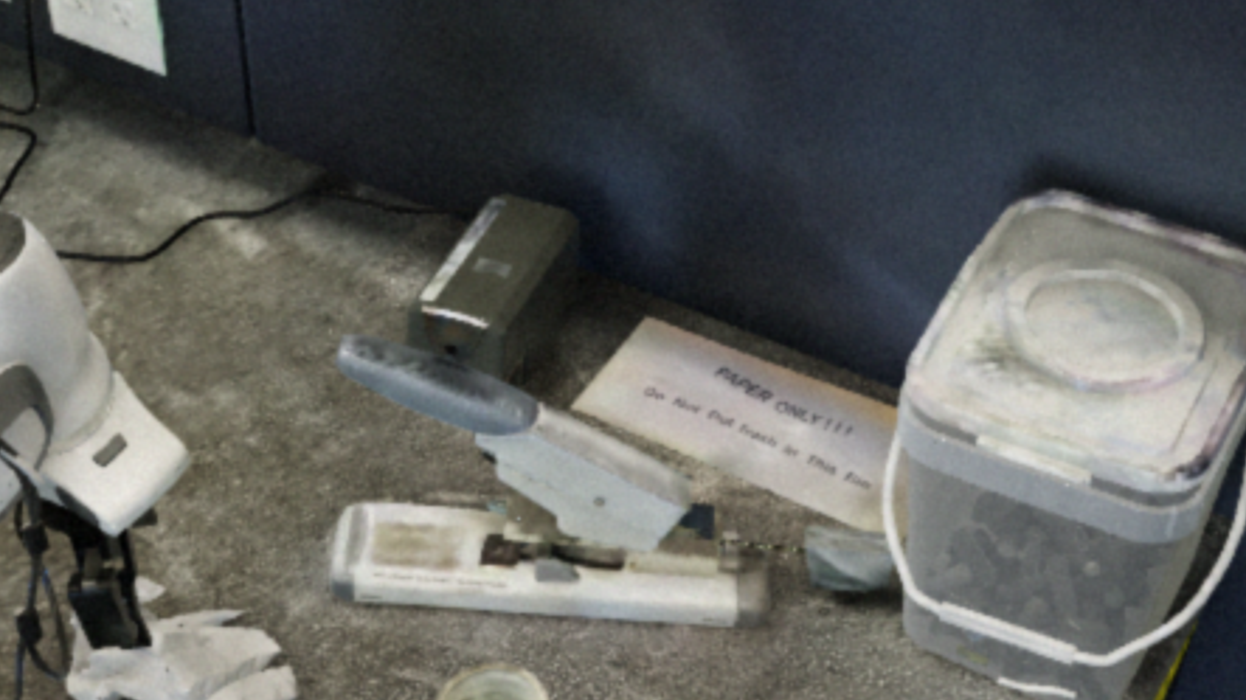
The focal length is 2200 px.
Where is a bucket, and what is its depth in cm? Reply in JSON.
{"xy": [1002, 603], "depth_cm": 142.0}
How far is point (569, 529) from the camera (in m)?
1.514
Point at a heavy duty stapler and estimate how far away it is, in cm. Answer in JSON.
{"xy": [651, 555], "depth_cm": 152.3}
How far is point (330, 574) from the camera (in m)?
1.569
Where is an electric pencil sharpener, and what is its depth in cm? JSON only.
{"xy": [510, 240], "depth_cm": 169.0}
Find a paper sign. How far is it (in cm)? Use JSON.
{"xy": [825, 465], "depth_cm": 163.1}
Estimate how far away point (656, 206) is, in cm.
171.8
